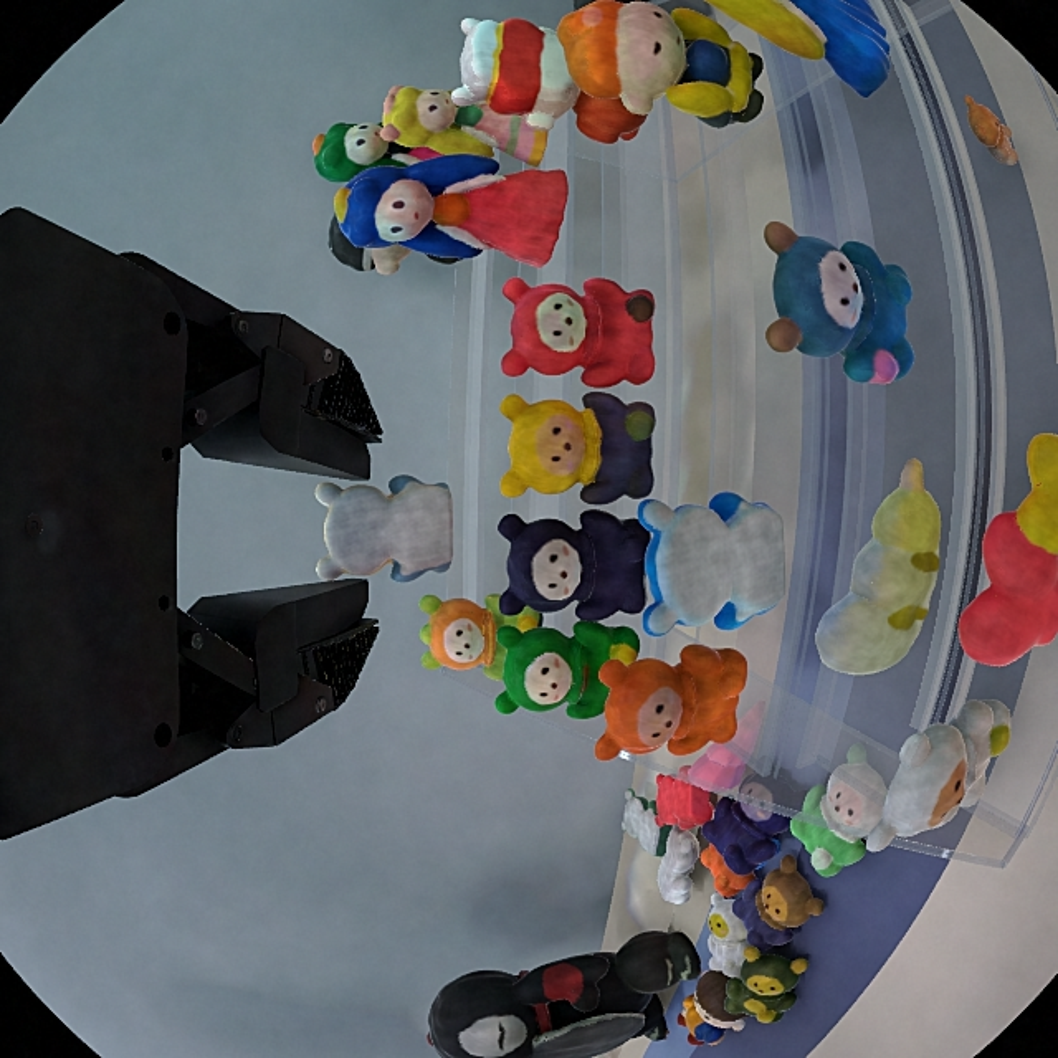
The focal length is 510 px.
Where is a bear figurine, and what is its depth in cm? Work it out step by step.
Location: (404, 516)
Opposite edges: (324, 529), (452, 529)
Span in the image = 452 - 324 = 128 px
Actual span ≈ 4.9 cm
Depth = focal length × actual span / span in the image = 510 × 4.9 / 128 = 19.5 cm
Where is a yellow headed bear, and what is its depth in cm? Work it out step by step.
Location: (595, 448)
Opposite edges: (507, 448), (650, 448)
Span in the image = 650 - 507 = 143 px
Actual span ≈ 5.1 cm
Depth = focal length × actual span / span in the image = 510 × 5.1 / 143 = 18.2 cm
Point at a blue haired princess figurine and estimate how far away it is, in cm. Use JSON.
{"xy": [447, 212], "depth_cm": 18.0}
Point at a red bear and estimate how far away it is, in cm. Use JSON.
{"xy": [541, 336], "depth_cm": 16.6}
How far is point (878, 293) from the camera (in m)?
0.109
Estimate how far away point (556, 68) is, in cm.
13.7
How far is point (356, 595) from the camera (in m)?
0.178
